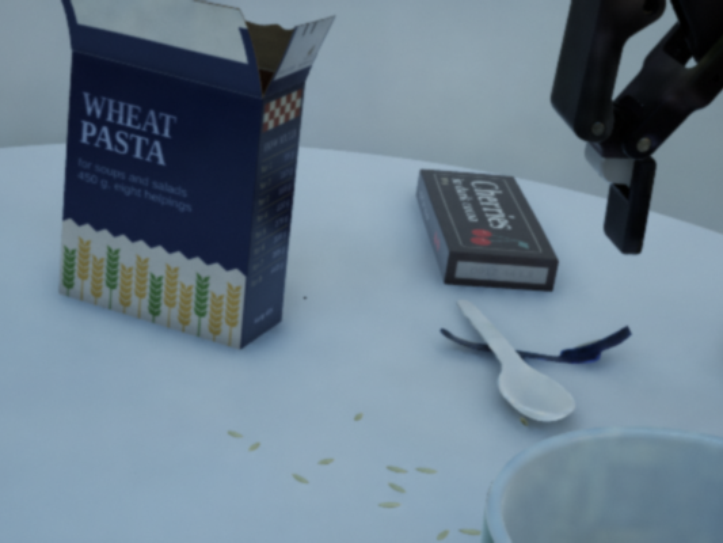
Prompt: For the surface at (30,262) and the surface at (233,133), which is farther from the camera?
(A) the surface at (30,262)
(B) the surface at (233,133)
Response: A

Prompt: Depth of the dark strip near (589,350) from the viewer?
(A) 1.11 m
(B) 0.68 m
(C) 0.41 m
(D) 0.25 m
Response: B

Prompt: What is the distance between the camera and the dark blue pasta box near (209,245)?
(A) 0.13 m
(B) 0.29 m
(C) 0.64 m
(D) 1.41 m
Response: C

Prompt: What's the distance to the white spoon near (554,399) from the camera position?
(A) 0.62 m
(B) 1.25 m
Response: A

